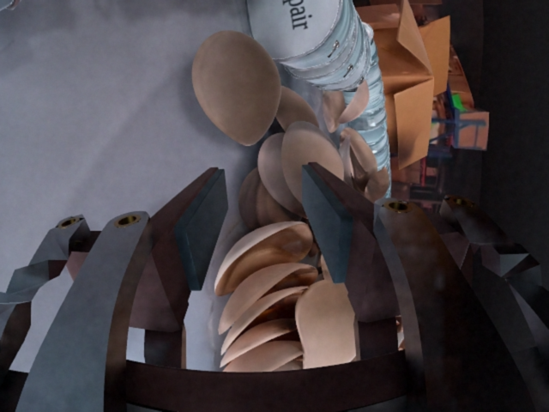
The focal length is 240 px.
**How far up or down in the gripper frame must the TCP shift to be aligned with the spot at pixel (293, 275) (mm)?**
Down 141 mm.

**How far must you still advance to be level with the spot at pixel (329, 1) (mm)?**
Approx. 127 mm.

**in my own camera frame should I move up or down so I'm pointing straight at the spot at pixel (324, 352)**
Down.

